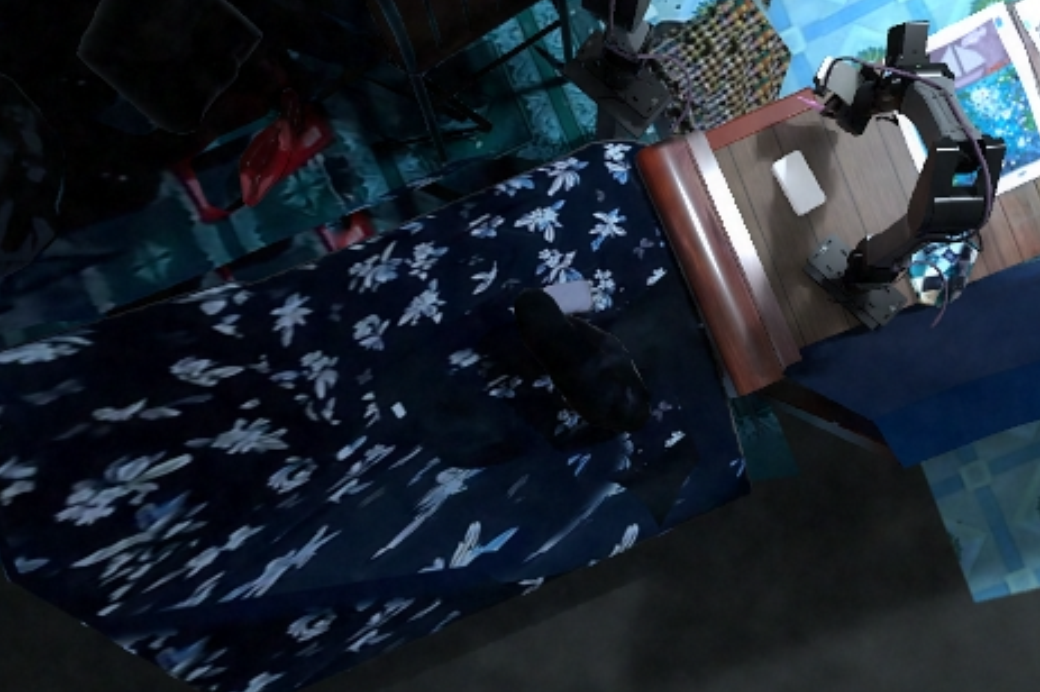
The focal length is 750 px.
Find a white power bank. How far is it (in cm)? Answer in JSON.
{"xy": [791, 180], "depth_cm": 149.6}
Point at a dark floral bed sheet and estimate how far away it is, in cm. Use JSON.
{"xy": [409, 401], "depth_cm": 160.0}
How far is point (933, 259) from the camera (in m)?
1.448
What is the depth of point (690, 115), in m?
1.794
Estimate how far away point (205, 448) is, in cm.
168.0
